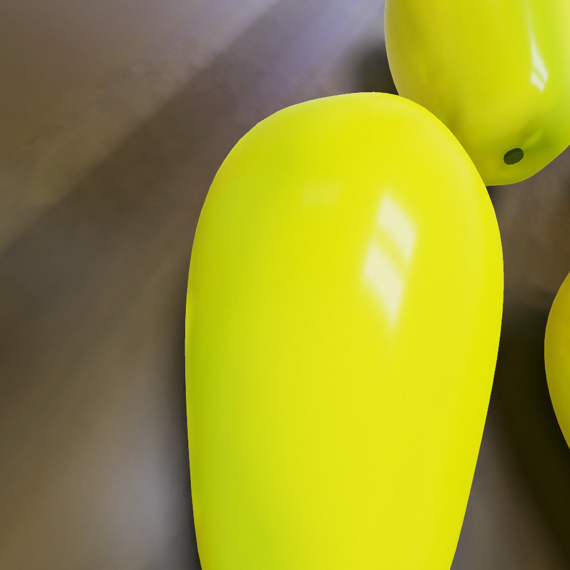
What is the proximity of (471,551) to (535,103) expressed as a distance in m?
0.12

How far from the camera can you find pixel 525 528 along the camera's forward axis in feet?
0.33

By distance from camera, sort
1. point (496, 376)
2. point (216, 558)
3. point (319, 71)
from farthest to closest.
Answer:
1. point (319, 71)
2. point (496, 376)
3. point (216, 558)

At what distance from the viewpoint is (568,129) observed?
12.4 cm

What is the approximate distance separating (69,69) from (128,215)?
0.218 feet

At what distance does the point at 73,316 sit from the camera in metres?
0.11

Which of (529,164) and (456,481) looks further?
(529,164)

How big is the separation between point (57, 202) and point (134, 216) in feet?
0.07

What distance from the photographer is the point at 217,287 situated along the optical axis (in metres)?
0.07

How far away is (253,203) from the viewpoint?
0.07 meters

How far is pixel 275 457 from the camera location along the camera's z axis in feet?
0.18

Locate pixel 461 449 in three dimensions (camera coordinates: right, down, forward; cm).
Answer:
(2.8, 2.6, 6.0)

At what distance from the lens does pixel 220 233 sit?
2.77 inches

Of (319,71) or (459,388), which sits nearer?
(459,388)

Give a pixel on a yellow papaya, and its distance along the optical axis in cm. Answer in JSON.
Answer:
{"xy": [370, 416], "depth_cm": 5.4}

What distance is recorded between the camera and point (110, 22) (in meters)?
0.17

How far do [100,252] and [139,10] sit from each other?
0.385 feet

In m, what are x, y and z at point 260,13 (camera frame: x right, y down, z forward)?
(-0.010, -0.121, 0.198)
